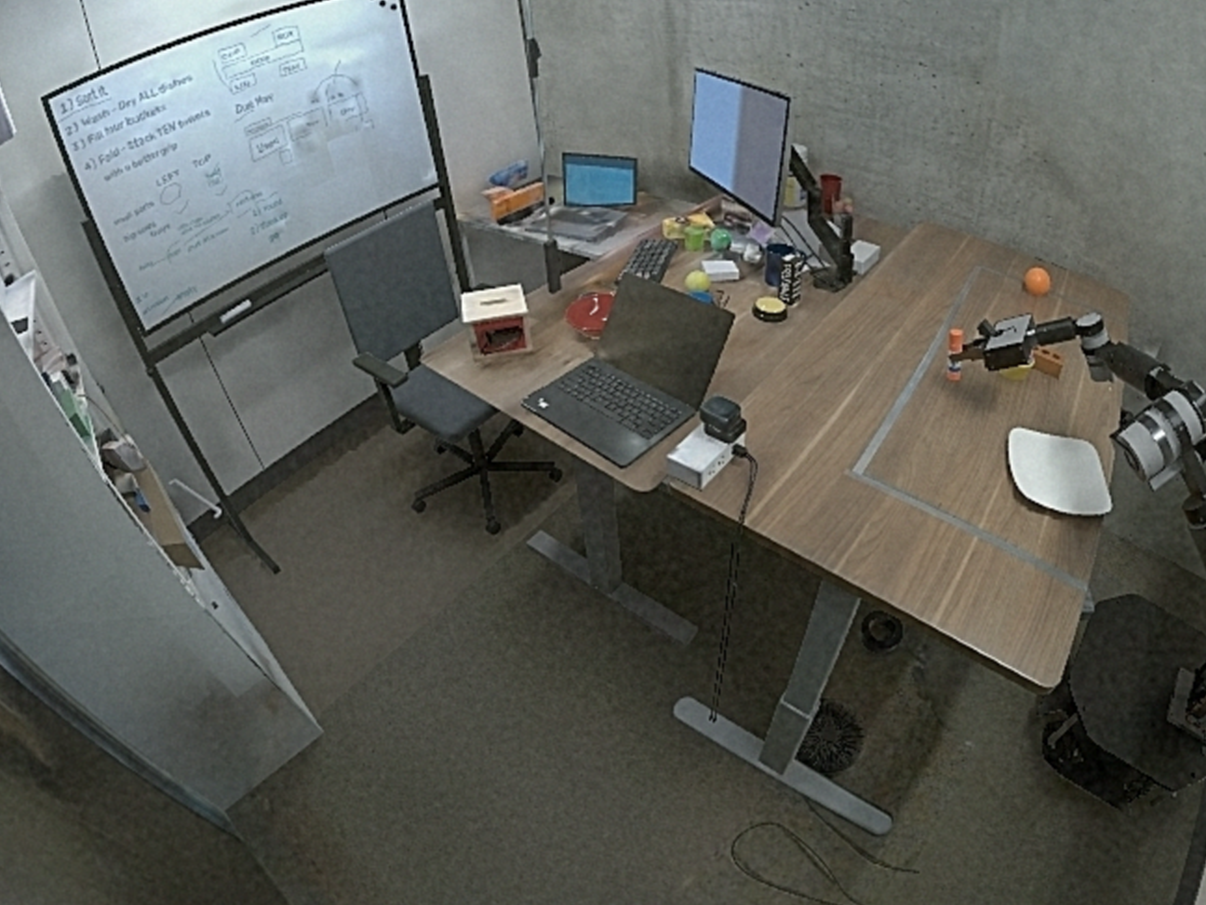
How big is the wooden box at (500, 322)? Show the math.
Actual size ≈ 14.7 cm
Endpoints: (465, 329), (528, 318)
Size in the image = √((528 - 465)² + (329 - 318)²) = 64 px
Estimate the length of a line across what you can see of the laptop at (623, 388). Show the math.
Actual size ≈ 38.6 cm
Endpoints: (580, 443), (696, 297)
Size in the image = √((696 - 580)² + (443 - 297)²) = 186 px
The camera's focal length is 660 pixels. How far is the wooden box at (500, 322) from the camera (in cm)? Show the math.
Depth = focal length · actual size / size in the image = 660 · 14.7 / 64 = 151.6 cm
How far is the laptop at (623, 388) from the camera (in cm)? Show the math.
Depth = focal length · actual size / size in the image = 660 · 38.6 / 186 = 137.0 cm
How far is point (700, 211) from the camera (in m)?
2.116
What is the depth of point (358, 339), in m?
2.019
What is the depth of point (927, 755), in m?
1.446
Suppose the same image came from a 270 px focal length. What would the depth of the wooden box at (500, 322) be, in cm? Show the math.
Depth = focal length · actual size / size in the image = 270 · 14.7 / 64 = 62.0 cm
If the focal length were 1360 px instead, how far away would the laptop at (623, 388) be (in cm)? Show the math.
Depth = focal length · actual size / size in the image = 1360 · 38.6 / 186 = 282.2 cm
